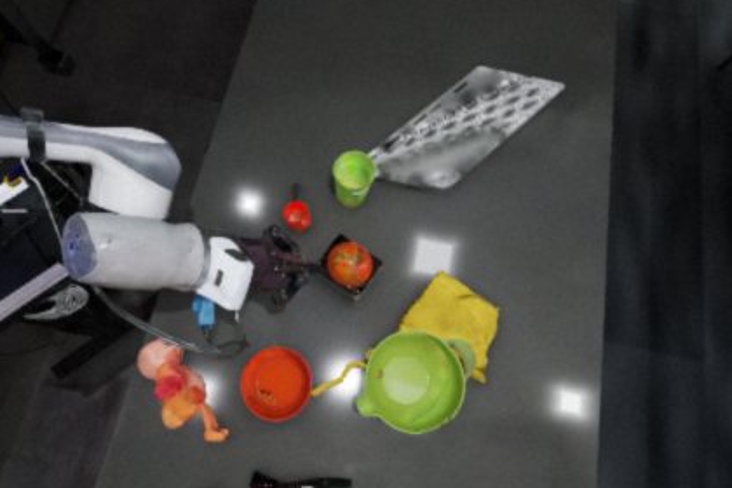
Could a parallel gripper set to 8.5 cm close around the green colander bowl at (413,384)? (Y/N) N
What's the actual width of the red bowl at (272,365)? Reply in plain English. Edge to edge, the red bowl at (272,365) spans 13.9 cm.
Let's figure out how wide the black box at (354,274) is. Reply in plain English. To fit around the black box at (354,274), the fingers should spread 11.1 cm.
